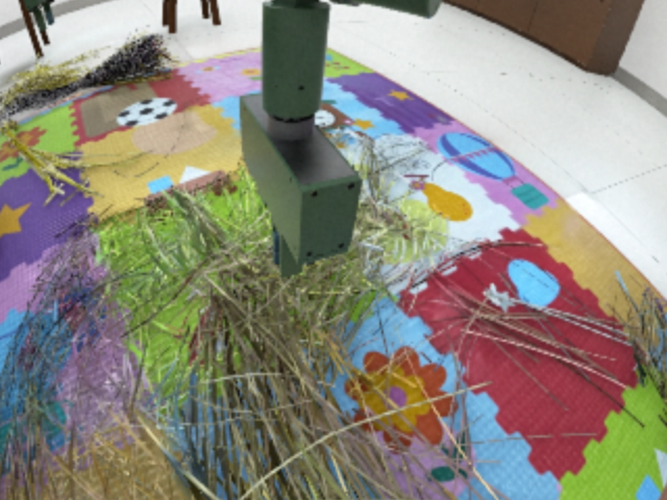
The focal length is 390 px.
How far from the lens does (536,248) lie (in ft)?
1.82

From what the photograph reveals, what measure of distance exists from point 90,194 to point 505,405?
670 mm

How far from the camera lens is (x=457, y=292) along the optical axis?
462 millimetres

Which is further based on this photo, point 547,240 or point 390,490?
point 547,240

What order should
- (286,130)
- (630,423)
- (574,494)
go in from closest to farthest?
(286,130)
(574,494)
(630,423)

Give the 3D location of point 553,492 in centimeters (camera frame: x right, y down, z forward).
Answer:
(23.5, 24.5, 29.9)

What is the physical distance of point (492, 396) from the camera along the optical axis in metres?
0.38

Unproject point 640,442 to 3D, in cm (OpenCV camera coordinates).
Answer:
(40.0, 22.9, 33.7)

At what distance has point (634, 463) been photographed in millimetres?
318

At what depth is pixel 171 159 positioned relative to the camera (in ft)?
2.03

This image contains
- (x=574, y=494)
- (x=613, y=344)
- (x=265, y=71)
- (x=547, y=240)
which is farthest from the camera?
(x=547, y=240)

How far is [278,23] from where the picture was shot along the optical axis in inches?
8.22

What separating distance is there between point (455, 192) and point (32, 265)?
67.1cm

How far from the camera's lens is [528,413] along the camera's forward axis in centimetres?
36.3

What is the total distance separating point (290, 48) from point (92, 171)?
0.55 metres

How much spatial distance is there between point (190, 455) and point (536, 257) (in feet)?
1.76

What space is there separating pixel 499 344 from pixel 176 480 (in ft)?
1.24

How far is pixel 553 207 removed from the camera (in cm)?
64.4

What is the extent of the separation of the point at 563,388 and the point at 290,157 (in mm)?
404

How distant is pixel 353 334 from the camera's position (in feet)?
1.33

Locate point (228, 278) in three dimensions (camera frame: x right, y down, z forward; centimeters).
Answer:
(-12.7, 3.2, 45.3)

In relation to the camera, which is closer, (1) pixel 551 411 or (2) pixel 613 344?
(1) pixel 551 411

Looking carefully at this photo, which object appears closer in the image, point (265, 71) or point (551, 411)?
point (265, 71)
